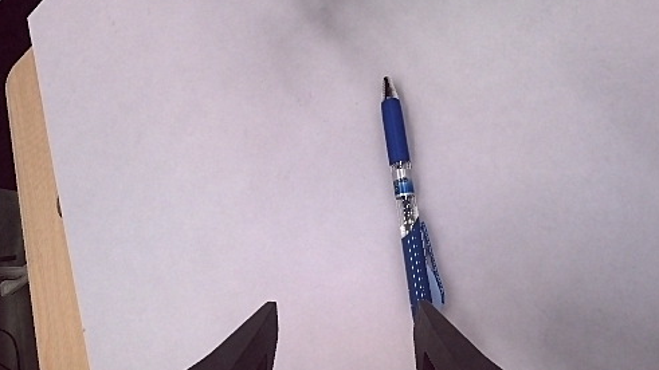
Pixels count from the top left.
Query: In the end effector's frame, what displacement reaches the point at (626, 333)?
Result: right by 0.118 m / down by 0.034 m / forward by 0.030 m
Query: In the end effector's frame, what displacement reaches the point at (648, 26)?
Result: right by 0.141 m / up by 0.083 m / forward by 0.106 m
Query: Please say if the blue click pen near (431, 288) is on the left or right of the tool.
Result: right
Query: What's the along-axis gap between the gripper tips and the blue click pen near (431, 288)?
Result: 0.057 m
